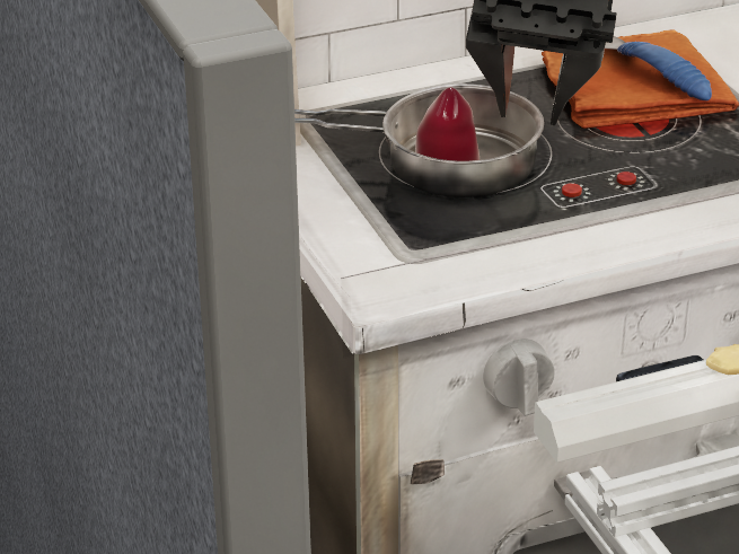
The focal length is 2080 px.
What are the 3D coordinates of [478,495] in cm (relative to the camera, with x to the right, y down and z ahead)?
(6.6, 13.1, 124.5)

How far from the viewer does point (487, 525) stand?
1260 millimetres

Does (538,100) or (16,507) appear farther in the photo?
(16,507)

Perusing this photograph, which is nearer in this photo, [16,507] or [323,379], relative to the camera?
[323,379]

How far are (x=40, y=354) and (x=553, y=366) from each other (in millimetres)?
409

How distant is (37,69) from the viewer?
120.7 cm

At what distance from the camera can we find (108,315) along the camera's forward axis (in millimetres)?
1160

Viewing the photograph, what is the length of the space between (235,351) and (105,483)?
38.4 centimetres

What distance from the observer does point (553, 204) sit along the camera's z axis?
1.238m

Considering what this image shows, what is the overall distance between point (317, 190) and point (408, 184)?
5.6 centimetres

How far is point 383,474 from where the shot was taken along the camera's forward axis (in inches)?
47.77

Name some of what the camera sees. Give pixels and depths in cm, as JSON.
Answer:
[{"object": "blue handled fork", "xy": [687, 81], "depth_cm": 132.8}, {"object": "stove knob", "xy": [508, 371], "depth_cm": 119.0}]

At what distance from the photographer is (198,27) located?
879mm

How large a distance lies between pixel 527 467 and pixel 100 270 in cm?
28.8

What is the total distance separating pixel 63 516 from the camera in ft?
4.900

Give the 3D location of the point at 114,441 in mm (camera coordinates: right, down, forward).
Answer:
(-151, 98, 1229)

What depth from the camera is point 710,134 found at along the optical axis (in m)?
1.308

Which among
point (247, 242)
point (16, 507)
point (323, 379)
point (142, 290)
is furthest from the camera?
point (16, 507)
